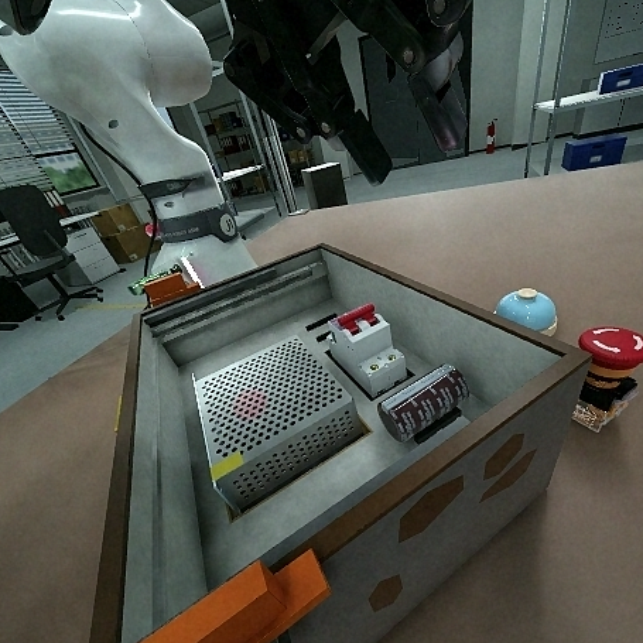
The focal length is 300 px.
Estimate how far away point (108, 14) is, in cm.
34.8
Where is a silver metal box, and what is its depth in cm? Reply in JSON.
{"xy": [253, 455], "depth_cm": 18.7}
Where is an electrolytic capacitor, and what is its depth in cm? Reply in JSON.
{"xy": [419, 411], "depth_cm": 19.7}
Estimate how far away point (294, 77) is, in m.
0.150
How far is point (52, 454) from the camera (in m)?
0.342
